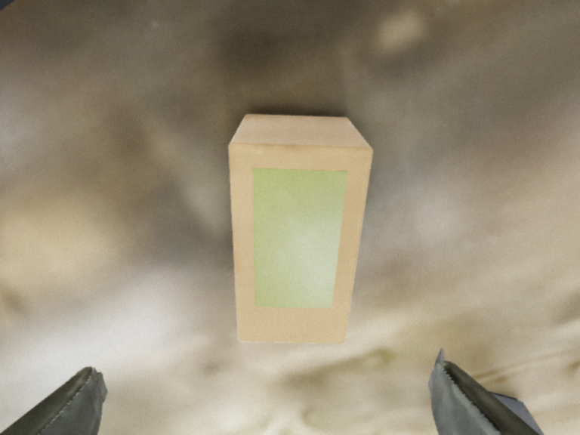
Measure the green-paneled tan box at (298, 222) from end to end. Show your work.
Physical size ≈ 12.2 cm
Edge pixels: (296, 342), (301, 115)
Size in the image = √((301 - 296)² + (342 - 115)²) = 227 px
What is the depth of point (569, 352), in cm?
28.7
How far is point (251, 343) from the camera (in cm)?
28.3
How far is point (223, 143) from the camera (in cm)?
20.6
